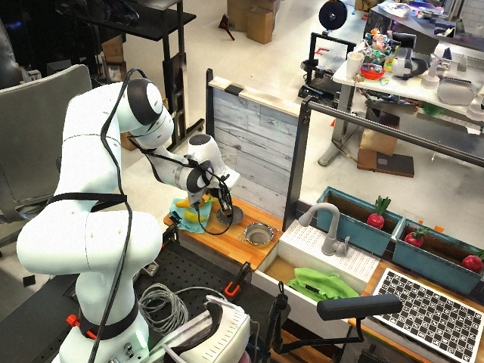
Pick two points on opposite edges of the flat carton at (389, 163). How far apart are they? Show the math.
Physical span ≈ 33.9 cm
Edge pixels: (357, 158), (413, 167)
Apparent span = √((413 − 357)² + (167 − 158)²) = 57 px
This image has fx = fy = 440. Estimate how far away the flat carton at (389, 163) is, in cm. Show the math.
Depth = focal length × physical span ÷ apparent span = 440 × 33.9 ÷ 57 = 261.7 cm
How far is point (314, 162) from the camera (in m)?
2.782
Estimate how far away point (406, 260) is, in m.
1.377
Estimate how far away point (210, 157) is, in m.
1.333
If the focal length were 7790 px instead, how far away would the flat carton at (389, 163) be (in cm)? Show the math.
Depth = focal length × physical span ÷ apparent span = 7790 × 33.9 ÷ 57 = 4633.0 cm
